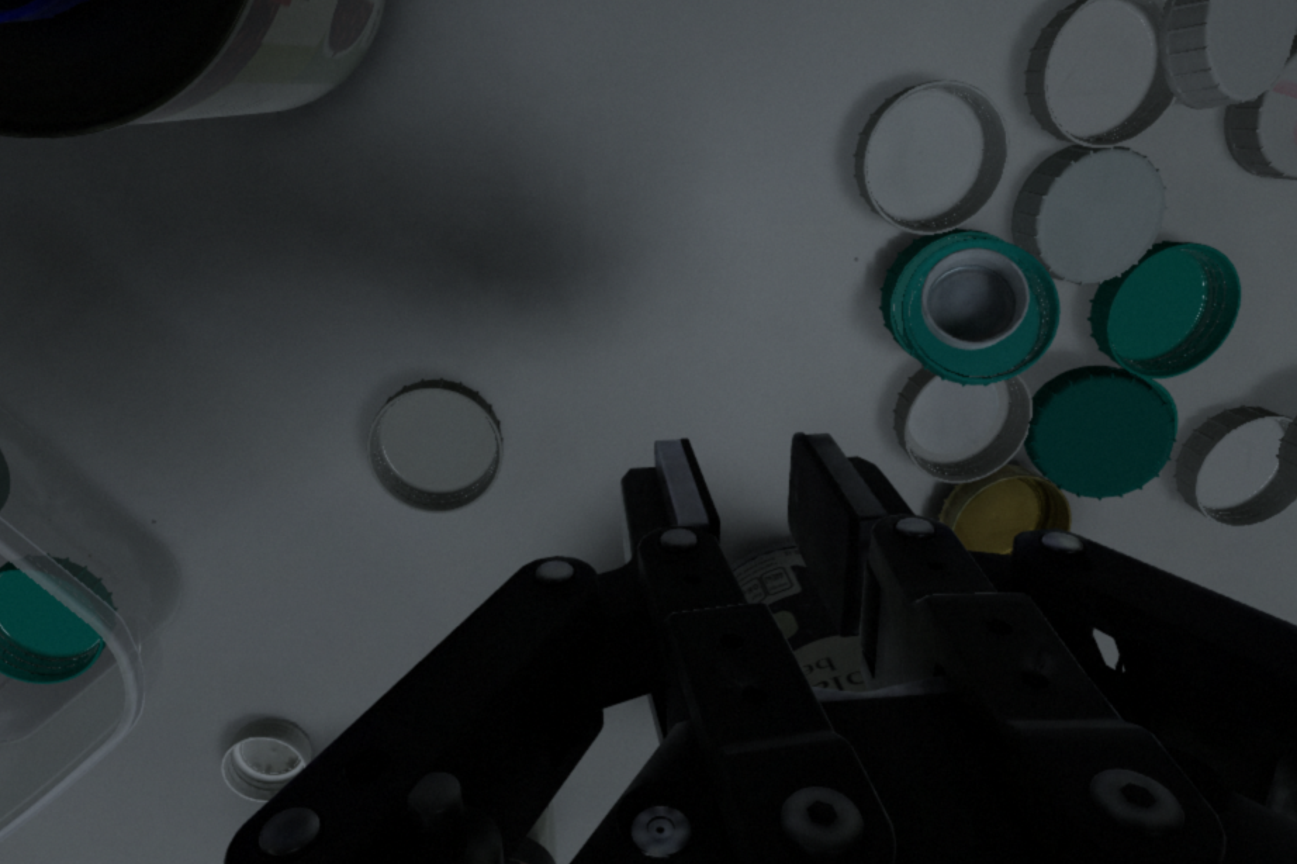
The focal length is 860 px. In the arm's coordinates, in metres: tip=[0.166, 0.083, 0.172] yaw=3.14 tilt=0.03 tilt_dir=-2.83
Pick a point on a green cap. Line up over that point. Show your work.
Green cap: at (1147, 321)
Going straight down, the gripper lands at: (666, 346)
Offset right in the image ≈ 0.151 m
Offset up in the image ≈ -0.001 m
Image right, in the arm's axes = (cos(yaw), sin(yaw)) = (cos(3.14), sin(3.14)) = (-1.000, 0.002)
Image up, in the arm's axes = (-sin(yaw), cos(yaw)) = (-0.002, -1.000)
Move = offset right × image right + offset up × image up = 0.151 × (-1.000, 0.002) + (-0.001) × (-0.002, -1.000) = (-0.151, 0.001) m
New position = tip + move = (0.166, 0.083) + (-0.151, 0.001) = (0.015, 0.084) m
Distance to move = √((-0.151)² + 0.001²) = 0.151 m
Lined up to begin with (within 0.02 m)? 0.151 ≥ 0.02, so no
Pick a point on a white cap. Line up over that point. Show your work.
White cap: at (1119, 83)
Going straight down, the gripper lands at: (666, 346)
Offset right in the image ≈ 0.130 m
Offset up in the image ≈ 0.069 m
Image right, in the arm's axes = (cos(yaw), sin(yaw)) = (cos(3.14), sin(3.14)) = (-1.000, 0.002)
Image up, in the arm's axes = (-sin(yaw), cos(yaw)) = (-0.002, -1.000)
Move = offset right × image right + offset up × image up = 0.130 × (-1.000, 0.002) + 0.069 × (-0.002, -1.000) = (-0.130, -0.069) m
New position = tip + move = (0.166, 0.083) + (-0.130, -0.069) = (0.036, 0.014) m
Distance to move = √((-0.130)² + (-0.069)²) = 0.147 m
Lined up to begin with (within 0.02 m)? 0.147 ≥ 0.02, so no
